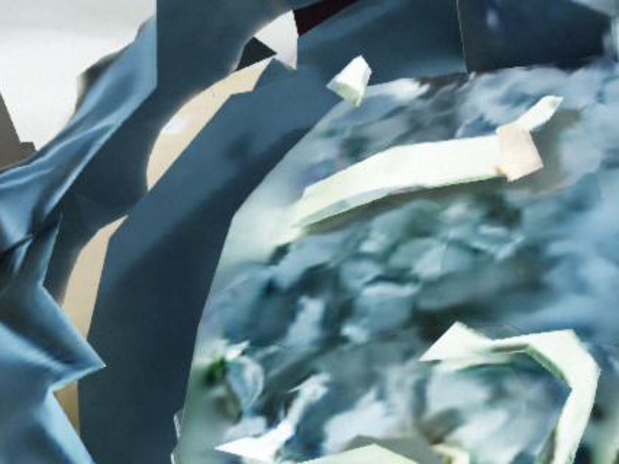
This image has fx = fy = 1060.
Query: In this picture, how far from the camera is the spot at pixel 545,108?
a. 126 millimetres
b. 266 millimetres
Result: b
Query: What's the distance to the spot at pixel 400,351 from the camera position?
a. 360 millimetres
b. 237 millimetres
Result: b
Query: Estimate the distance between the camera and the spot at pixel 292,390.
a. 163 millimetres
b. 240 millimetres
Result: b
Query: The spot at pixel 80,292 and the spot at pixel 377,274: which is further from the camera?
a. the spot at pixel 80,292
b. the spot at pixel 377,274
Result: a
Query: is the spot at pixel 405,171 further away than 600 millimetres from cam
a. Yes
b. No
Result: b
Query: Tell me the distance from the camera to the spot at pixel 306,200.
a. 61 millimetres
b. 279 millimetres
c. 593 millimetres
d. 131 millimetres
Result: b
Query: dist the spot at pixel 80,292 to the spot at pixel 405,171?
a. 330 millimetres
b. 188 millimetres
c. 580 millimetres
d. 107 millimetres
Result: b
